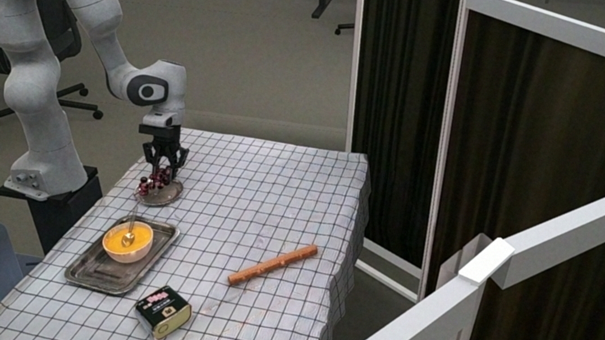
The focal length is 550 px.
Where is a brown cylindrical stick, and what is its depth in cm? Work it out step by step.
Pixel: (256, 270)
Opposite edges: (228, 280), (316, 248)
Apparent span = sqrt((316 - 228)**2 + (280 - 248)**2) = 94 px
Physical span ~ 23.7 cm
Depth = focal length * physical span / apparent span = 550 * 23.7 / 94 = 138.7 cm
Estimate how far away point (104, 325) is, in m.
1.21
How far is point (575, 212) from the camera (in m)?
0.44
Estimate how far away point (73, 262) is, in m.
1.35
